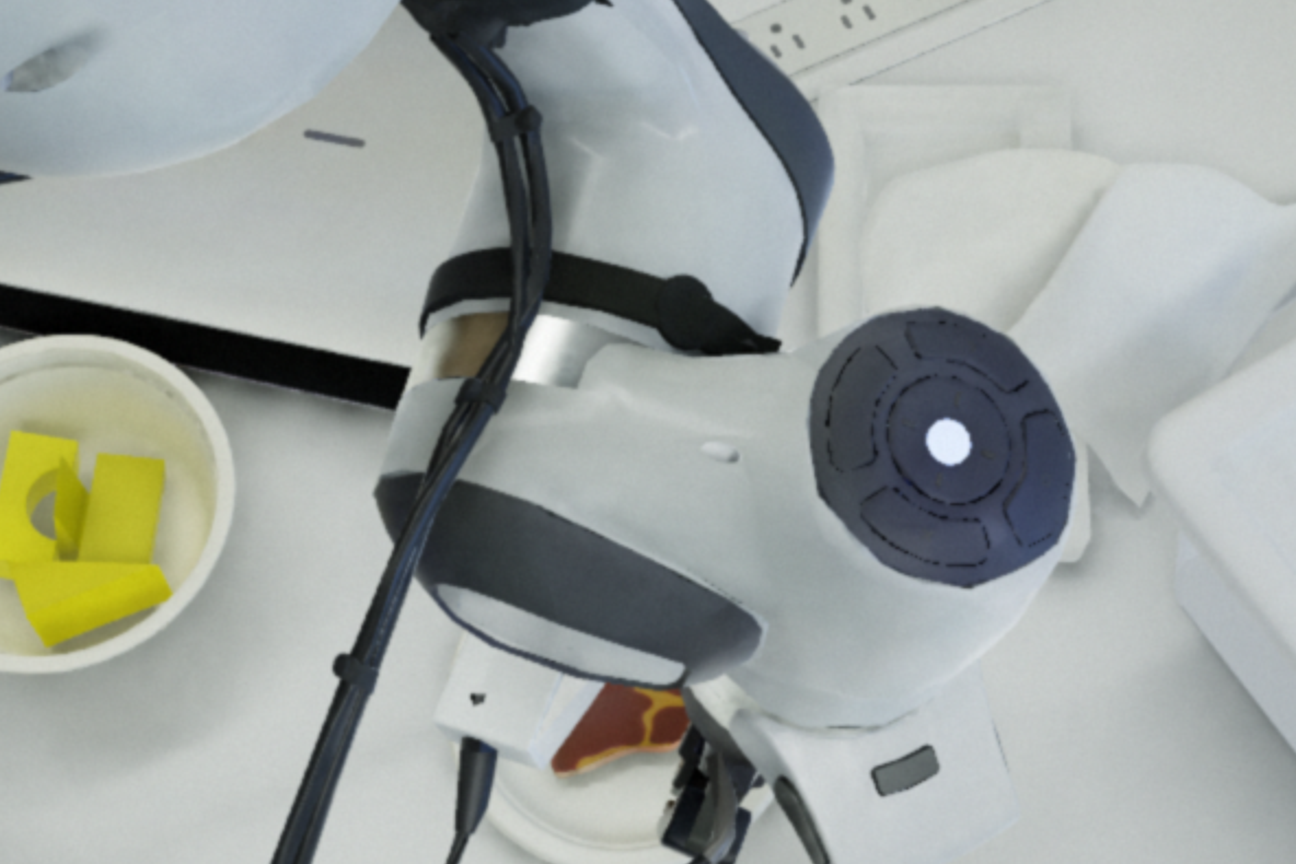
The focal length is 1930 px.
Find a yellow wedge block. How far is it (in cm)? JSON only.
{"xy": [136, 587], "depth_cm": 83.1}
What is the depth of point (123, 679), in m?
0.845
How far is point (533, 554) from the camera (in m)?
0.484
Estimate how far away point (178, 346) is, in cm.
88.6
